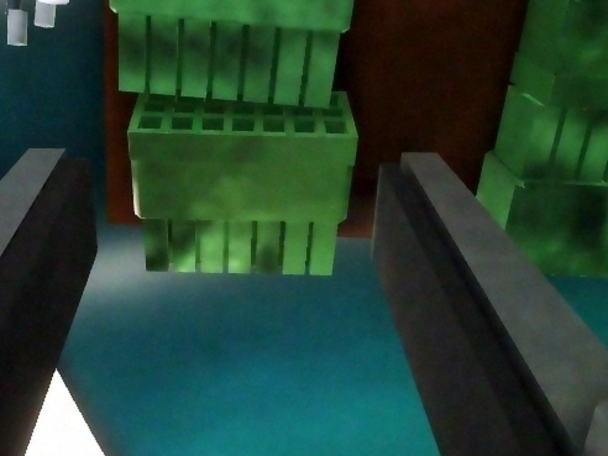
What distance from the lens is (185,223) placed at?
0.084 metres

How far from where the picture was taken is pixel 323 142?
3.05 inches

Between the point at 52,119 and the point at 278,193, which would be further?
the point at 52,119

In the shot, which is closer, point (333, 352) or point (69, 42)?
point (69, 42)

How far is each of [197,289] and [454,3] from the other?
0.203 feet

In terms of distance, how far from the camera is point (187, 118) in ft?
0.258

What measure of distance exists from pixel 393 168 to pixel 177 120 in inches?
0.99

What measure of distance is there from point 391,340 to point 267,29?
0.070m

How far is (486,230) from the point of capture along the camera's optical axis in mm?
65

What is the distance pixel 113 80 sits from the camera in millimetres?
86

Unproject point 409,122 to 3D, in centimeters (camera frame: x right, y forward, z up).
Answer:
(1.4, 9.2, 1.4)

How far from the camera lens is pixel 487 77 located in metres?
0.091

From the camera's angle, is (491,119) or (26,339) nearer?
(26,339)

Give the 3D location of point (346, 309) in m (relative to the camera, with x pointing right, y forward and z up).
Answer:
(0.007, 0.123, -0.014)

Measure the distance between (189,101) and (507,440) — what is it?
5.4cm

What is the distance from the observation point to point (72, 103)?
102mm

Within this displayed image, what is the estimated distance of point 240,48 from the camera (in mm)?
75
